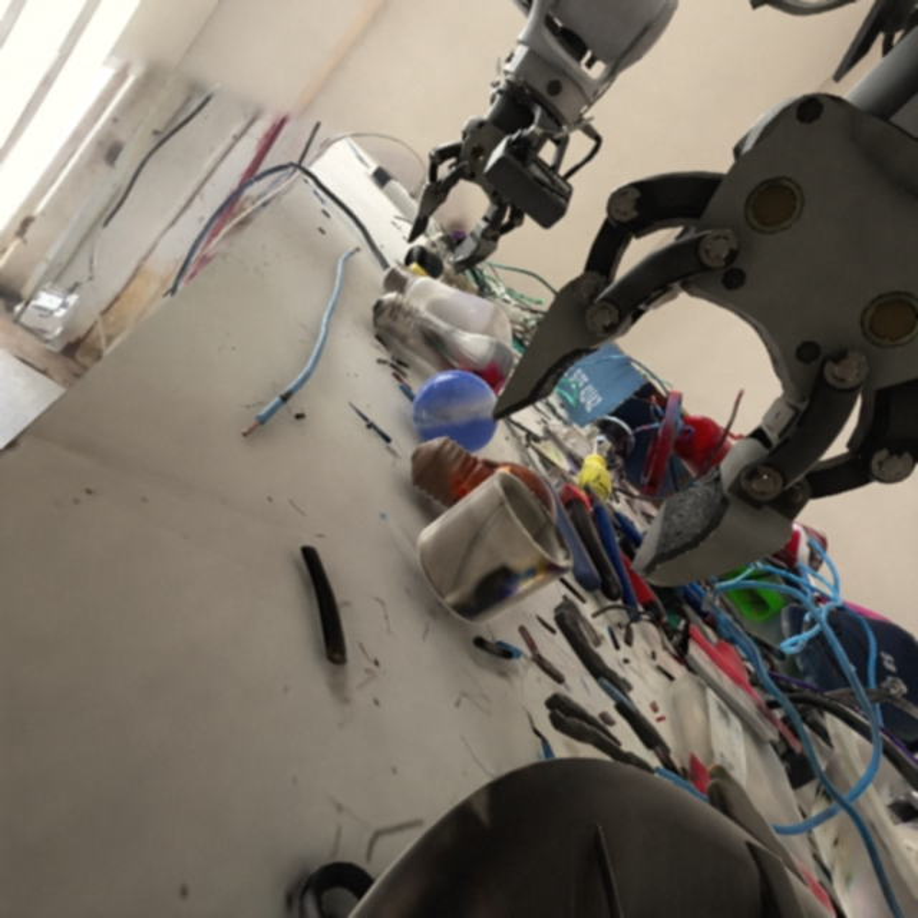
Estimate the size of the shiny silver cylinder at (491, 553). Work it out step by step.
Actual span ~ 3.9 cm
Edges: (457, 502), (523, 600)
Span in the image = sqrt((523 - 457)**2 + (600 - 502)**2) = 118 px
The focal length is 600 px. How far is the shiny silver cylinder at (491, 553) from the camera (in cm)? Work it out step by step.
Depth = focal length * actual span / span in the image = 600 * 3.9 / 118 = 19.8 cm
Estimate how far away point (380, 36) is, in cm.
141.3
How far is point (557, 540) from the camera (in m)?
0.218
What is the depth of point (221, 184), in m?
1.528
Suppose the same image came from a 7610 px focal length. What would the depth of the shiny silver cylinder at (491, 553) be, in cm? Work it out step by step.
Depth = focal length * actual span / span in the image = 7610 * 3.9 / 118 = 251.5 cm
